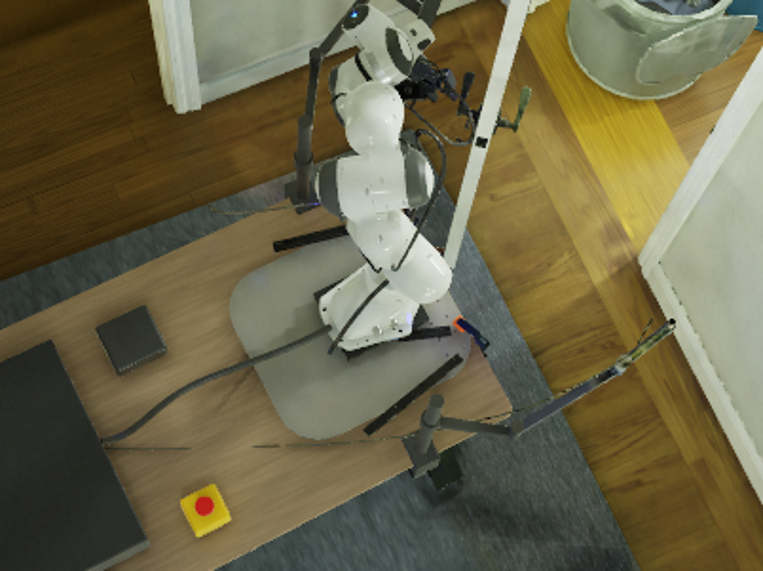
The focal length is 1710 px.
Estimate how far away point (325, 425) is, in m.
3.724
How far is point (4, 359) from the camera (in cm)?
368.4
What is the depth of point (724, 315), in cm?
434.0
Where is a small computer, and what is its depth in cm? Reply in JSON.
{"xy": [131, 351], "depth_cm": 367.5}
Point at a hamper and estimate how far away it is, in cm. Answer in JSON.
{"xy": [629, 31], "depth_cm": 465.7}
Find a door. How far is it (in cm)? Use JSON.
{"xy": [492, 110], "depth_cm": 368.5}
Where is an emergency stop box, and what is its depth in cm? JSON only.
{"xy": [204, 503], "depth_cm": 354.6}
